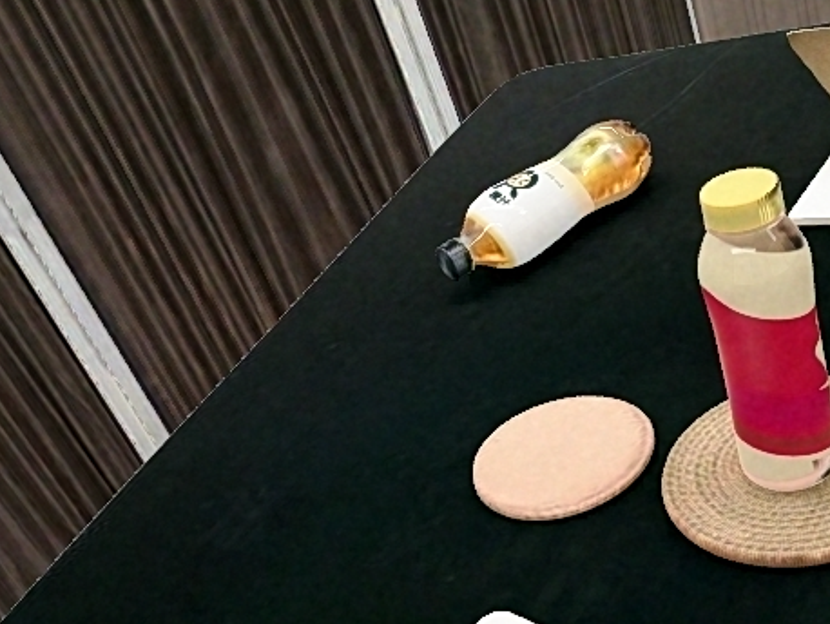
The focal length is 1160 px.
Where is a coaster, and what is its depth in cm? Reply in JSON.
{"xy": [613, 452], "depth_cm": 73.0}
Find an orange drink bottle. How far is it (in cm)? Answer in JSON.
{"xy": [588, 176], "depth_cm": 97.7}
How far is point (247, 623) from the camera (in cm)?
72.2
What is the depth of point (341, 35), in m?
1.477
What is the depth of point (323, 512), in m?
0.791
